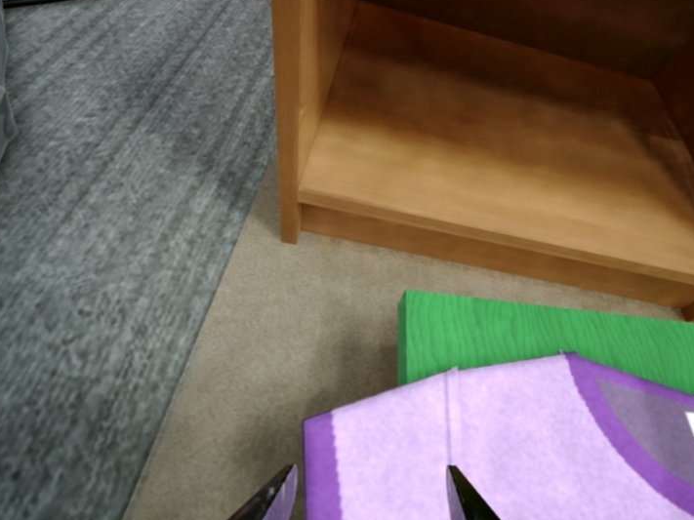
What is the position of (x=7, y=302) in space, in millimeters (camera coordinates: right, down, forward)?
(-230, 30, 301)

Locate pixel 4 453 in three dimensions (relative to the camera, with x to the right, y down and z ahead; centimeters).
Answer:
(-19.5, 11.2, 25.3)

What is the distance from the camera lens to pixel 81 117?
1.320ft

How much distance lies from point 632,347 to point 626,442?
0.061 meters

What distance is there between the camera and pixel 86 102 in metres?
0.413

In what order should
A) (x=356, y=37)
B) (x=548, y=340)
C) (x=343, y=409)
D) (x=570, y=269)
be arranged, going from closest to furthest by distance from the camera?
1. (x=343, y=409)
2. (x=548, y=340)
3. (x=570, y=269)
4. (x=356, y=37)

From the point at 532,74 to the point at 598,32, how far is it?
100mm

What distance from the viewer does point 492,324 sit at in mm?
214

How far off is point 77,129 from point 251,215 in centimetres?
19.1

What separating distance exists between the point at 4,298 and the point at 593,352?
39.0 centimetres

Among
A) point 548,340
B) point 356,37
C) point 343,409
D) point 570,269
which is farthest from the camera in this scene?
point 356,37

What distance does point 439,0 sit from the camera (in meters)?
0.424

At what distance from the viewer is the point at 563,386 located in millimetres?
194

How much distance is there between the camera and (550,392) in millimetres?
191

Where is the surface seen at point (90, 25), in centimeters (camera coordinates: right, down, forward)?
(-28.4, -26.4, 47.9)

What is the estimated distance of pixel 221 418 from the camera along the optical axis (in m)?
0.259

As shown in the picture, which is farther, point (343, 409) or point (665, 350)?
point (665, 350)

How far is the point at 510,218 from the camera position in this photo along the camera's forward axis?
288mm

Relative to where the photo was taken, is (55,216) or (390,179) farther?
(55,216)

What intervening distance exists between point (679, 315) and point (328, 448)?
0.373m

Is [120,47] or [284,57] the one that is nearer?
[284,57]

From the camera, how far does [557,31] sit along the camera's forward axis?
0.422 meters

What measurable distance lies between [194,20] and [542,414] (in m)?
0.575
